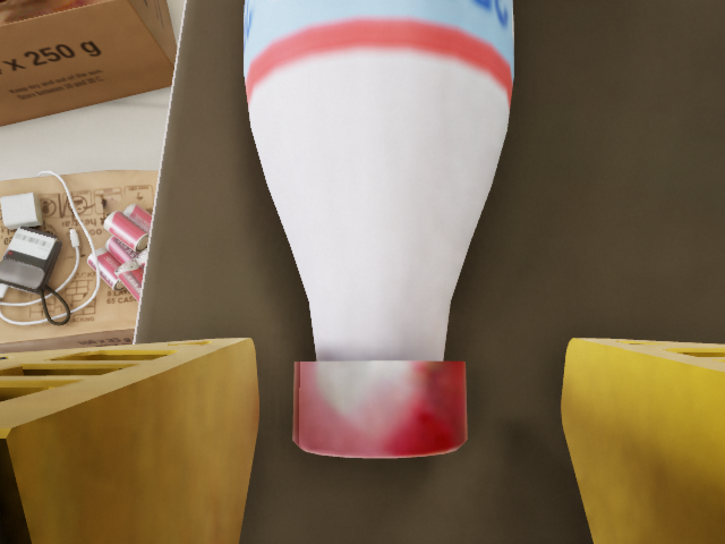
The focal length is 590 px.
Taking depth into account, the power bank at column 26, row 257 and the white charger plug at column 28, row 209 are 7.3 centimeters apart.
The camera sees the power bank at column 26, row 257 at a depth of 85.0 centimeters.
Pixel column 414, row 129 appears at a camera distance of 8.1 centimeters.
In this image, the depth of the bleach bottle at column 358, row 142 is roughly 8.1 centimeters.
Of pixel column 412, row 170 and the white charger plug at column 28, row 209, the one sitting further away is the white charger plug at column 28, row 209.
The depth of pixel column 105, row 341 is 92.8 centimeters.
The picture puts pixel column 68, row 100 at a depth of 111.6 centimeters.
